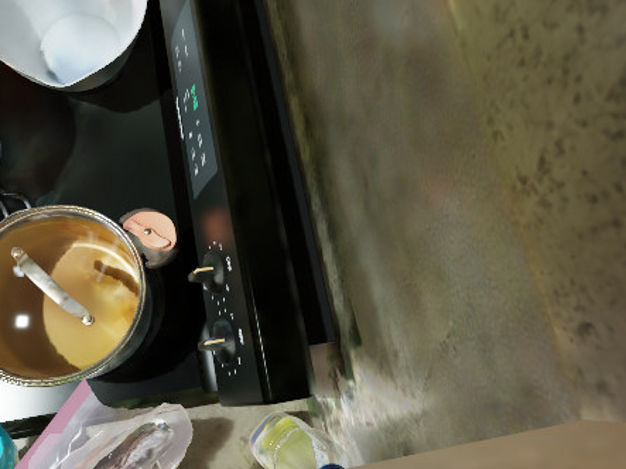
Input: How much distance separates the camera from the white mixing bowl near (72, 28) in inches? No need to be exact. Return JSON.
Output: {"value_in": 33}
Input: depth of point (578, 232)
Measure in inches. No need to be exact. Return JSON.
Output: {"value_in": 10}
Input: how far away is point (252, 137) from the camera in this shot
Measure in inches. No need to be exact. Return JSON.
Output: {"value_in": 22}
Input: how far away is point (252, 137) from the white mixing bowl near (72, 28)
Measure in inches. No need to be exact. Return JSON.
Output: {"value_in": 20}
Input: Please tell me the depth of point (527, 192) as seen from the camera. Measure in inches. No need to be exact. Return JSON.
Output: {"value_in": 11}
Input: Estimate depth: point (455, 410). Measure in inches. No need to be exact. Return JSON.
Output: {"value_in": 14}
Input: Between point (527, 192) and point (335, 85), what's the distance in inches? No need to be exact. Return JSON.
Output: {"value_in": 11}
Input: What's the camera depth reading for point (424, 222) in inches? No need to be exact. Return JSON.
Output: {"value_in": 15}
